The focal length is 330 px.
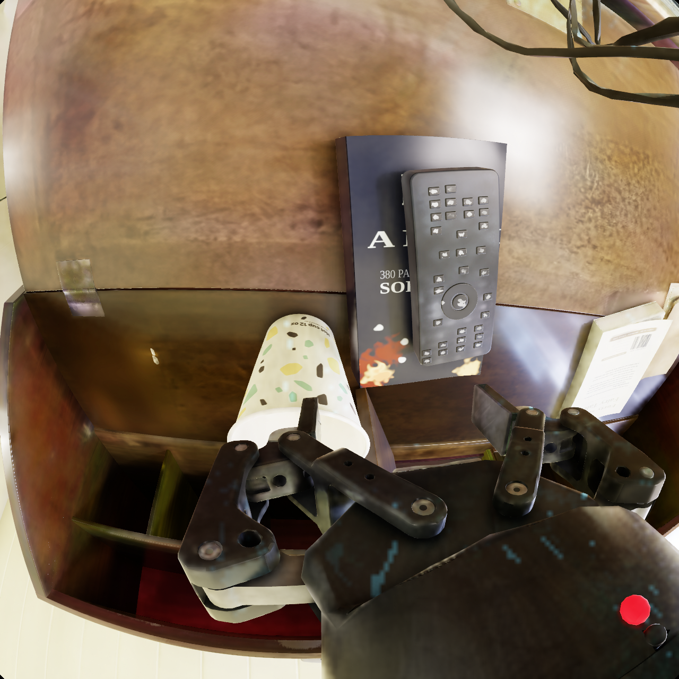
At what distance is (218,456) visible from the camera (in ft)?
0.329

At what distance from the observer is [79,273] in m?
0.222

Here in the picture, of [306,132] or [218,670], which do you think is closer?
[306,132]

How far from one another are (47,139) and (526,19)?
15.62 inches

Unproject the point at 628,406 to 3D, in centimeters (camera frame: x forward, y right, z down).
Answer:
(44.0, 54.4, 12.6)

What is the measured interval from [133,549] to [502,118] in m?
0.630

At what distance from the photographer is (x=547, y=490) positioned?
7.4cm

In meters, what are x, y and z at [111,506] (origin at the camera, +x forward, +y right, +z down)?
(0.372, -0.348, 0.256)

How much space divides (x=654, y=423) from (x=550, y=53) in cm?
69.6

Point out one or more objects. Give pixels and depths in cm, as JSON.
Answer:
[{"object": "remote control", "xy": [462, 307], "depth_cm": 21.0}, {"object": "cream book", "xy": [605, 382], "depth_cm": 33.7}]

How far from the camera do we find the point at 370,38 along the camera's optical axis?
15.6 cm

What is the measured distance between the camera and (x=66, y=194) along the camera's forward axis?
18.6 centimetres

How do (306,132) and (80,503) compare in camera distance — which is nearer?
(306,132)

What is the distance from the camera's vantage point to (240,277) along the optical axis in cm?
24.4

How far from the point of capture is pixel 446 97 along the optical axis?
0.181 m

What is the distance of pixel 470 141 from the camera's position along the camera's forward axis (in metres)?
0.173

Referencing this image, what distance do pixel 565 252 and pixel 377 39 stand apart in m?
0.241

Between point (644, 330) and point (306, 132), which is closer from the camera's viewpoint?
point (306, 132)
